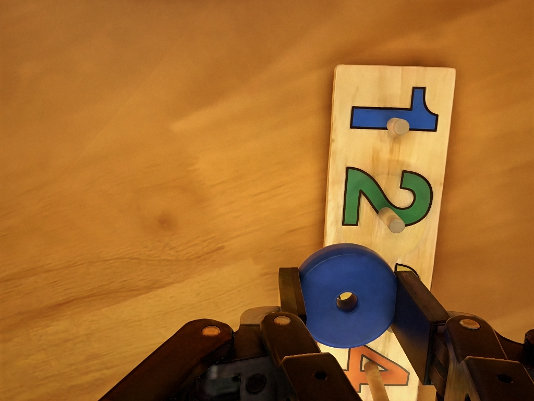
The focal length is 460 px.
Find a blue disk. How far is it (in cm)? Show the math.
Position in the image: (370, 313)
Edge pixels: (342, 242), (357, 347)
Size in the image = √((357 - 342)² + (347 - 242)²) = 106 px
Physical size ≈ 3.8 cm
Distance from the camera = focal length · physical size / size in the image = 460 · 3.8 / 106 = 16.5 cm
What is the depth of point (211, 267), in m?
0.23
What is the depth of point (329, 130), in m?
0.22
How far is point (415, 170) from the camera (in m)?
0.21
